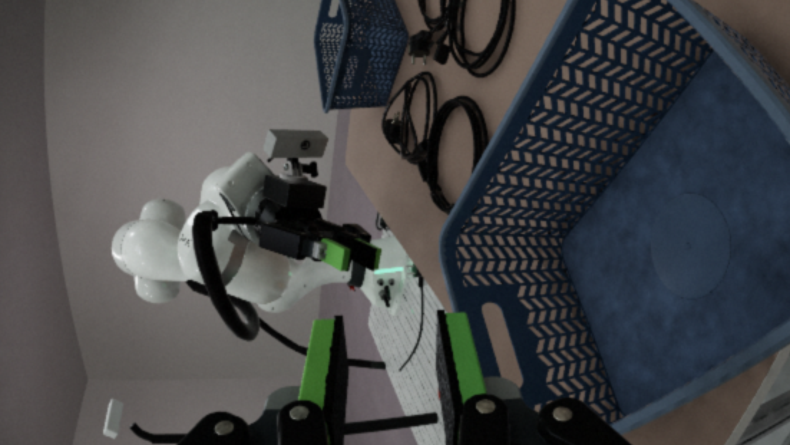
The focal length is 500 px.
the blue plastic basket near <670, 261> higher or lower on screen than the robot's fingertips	higher
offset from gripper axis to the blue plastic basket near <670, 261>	21cm to the right, 6cm down
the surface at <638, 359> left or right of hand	right
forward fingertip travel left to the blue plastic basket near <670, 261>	16cm
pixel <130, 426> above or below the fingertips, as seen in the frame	below
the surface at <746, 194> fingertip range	27cm
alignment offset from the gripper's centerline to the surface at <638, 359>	20cm to the right, 15cm down
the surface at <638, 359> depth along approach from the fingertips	16cm
